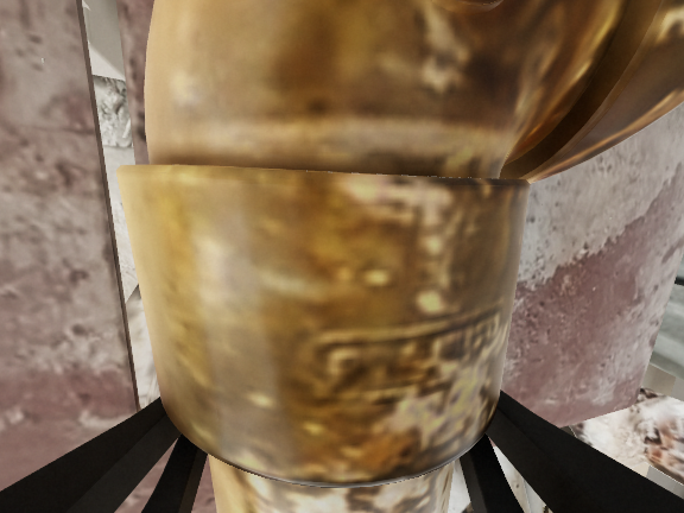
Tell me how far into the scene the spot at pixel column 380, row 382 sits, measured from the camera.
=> 2.0 inches
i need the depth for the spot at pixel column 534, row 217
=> 7.6 inches
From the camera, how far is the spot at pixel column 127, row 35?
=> 4.3 inches
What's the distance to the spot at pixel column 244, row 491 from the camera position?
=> 3.0 inches
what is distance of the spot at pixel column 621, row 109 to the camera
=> 2.6 inches
